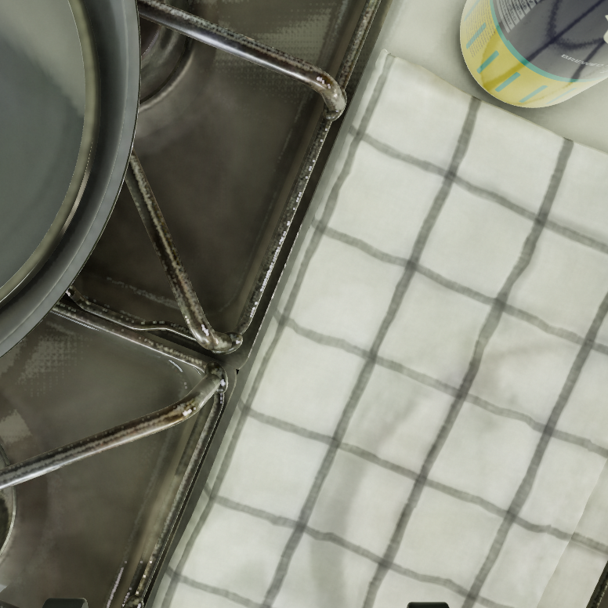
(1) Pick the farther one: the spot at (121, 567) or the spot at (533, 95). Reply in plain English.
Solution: I think the spot at (121, 567).
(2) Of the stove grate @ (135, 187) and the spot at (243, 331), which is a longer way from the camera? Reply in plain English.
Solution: The spot at (243, 331) is the more distant one.
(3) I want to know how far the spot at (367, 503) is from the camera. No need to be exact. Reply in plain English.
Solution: The camera is 25 centimeters from the spot at (367, 503).
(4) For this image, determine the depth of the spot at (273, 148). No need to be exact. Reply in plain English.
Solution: 26 centimeters.
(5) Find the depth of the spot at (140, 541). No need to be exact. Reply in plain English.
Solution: About 27 centimeters.
